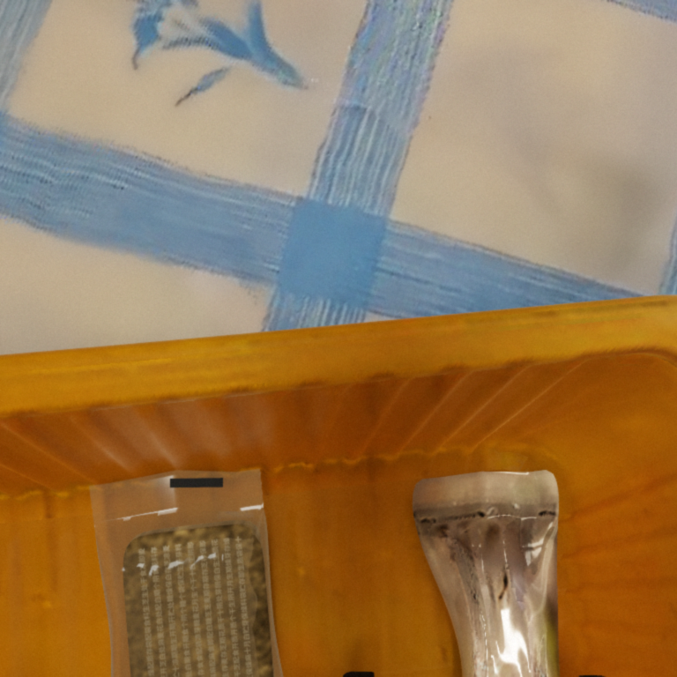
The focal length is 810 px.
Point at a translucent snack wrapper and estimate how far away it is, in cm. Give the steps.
Position in the image: (499, 584)
Edges: (432, 574), (556, 573)
Size in the image = sqrt((556 - 432)**2 + (574 - 573)**2) = 124 px
Actual size ~ 3.4 cm
Depth = focal length * actual size / size in the image = 810 * 3.4 / 124 = 22.2 cm
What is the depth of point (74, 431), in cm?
18.3
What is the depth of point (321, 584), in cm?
22.9
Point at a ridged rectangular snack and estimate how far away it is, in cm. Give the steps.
Position in the image: (198, 533)
Edges: (103, 586), (269, 569)
Size in the image = sqrt((269 - 103)**2 + (586 - 569)**2) = 167 px
Actual size ~ 4.1 cm
Depth = focal length * actual size / size in the image = 810 * 4.1 / 167 = 19.9 cm
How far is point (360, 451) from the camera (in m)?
0.224
